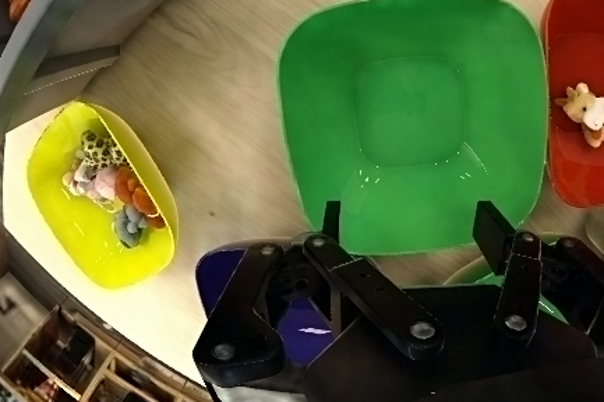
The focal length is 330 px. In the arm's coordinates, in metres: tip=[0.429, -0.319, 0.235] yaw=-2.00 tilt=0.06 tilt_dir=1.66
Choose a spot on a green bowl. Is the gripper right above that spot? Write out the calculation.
Green bowl: pixel (355, 85)
Spot straight below the gripper: (390, 137)
Offset right in the picture ≈ -0.033 m
Offset up in the picture ≈ 0.049 m
Picture right, in the arm's axes = (cos(yaw), sin(yaw)) = (cos(-2.00), sin(-2.00)) = (-0.416, -0.909)
Picture up, in the arm's axes = (-sin(yaw), cos(yaw)) = (0.909, -0.416)
Move = offset right × picture right + offset up × picture up = -0.033 × (-0.416, -0.909) + 0.049 × (0.909, -0.416) = (0.058, 0.010) m
Target = tip + move = (0.429, -0.319) + (0.058, 0.010) = (0.487, -0.309) m
Distance to move = √(0.058² + 0.010²) = 0.059 m
Lined up (within 0.02 m)? 0.059 ≥ 0.02, so no
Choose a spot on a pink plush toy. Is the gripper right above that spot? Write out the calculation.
Pink plush toy: pixel (103, 182)
Spot straight below the gripper: (390, 137)
Offset right in the picture ≈ -0.314 m
Offset up in the picture ≈ -0.034 m
Picture right, in the arm's axes = (cos(yaw), sin(yaw)) = (cos(-2.00), sin(-2.00)) = (-0.416, -0.909)
Picture up, in the arm's axes = (-sin(yaw), cos(yaw)) = (0.909, -0.416)
Move = offset right × picture right + offset up × picture up = -0.314 × (-0.416, -0.909) + (-0.034) × (0.909, -0.416) = (0.100, 0.300) m
Target = tip + move = (0.429, -0.319) + (0.100, 0.300) = (0.529, -0.019) m
Distance to move = √(0.100² + 0.300²) = 0.316 m
Lined up (within 0.02 m)? 0.316 ≥ 0.02, so no
